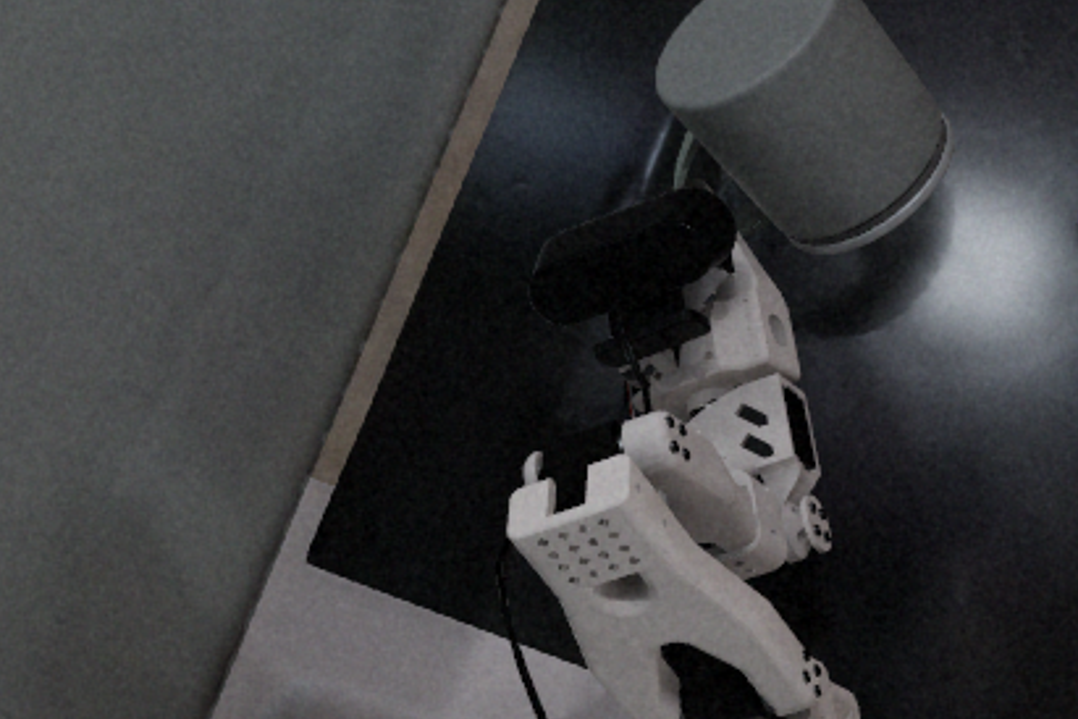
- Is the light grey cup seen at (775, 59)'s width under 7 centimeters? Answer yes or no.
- No.
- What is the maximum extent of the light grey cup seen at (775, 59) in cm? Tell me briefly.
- around 12.7 centimeters
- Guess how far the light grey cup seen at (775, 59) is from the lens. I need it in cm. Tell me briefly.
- 113.8 centimeters, roughly.
